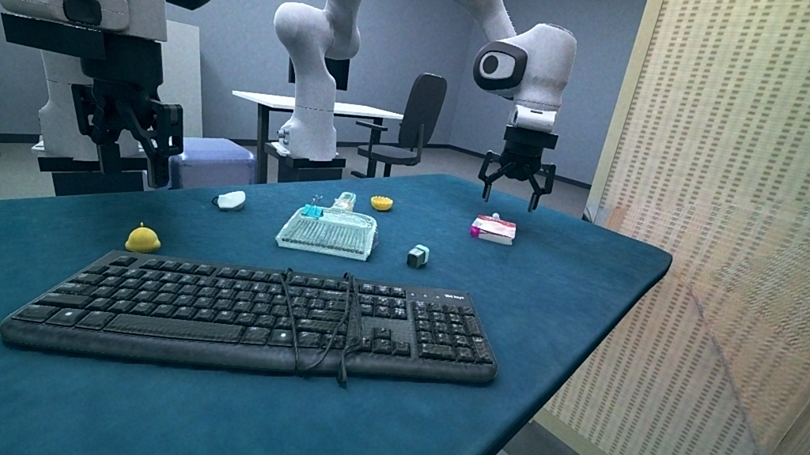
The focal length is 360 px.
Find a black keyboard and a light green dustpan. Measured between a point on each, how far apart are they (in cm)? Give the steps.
Black keyboard: pixel (224, 310), depth ≈ 36.5 cm
Light green dustpan: pixel (331, 237), depth ≈ 57.5 cm
Gap in the image plane ≈ 9.4 cm
Depth gap = 57.5 - 36.5 = 21.0 cm
Straight-line distance = √(gap in the image plane² + depth gap²) = √(9.4² + 21.0²) = 23.0 cm
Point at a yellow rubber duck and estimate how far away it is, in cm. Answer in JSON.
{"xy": [145, 245], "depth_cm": 47.0}
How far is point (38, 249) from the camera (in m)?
0.444
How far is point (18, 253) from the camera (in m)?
0.430
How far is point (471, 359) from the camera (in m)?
0.359
